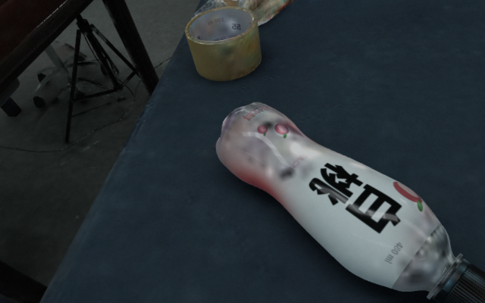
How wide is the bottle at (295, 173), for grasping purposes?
The bottle at (295, 173): about 6.0 centimeters.
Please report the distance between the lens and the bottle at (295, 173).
Depth: 22.1 centimeters.
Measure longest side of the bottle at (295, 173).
It's 17.9 centimeters long.
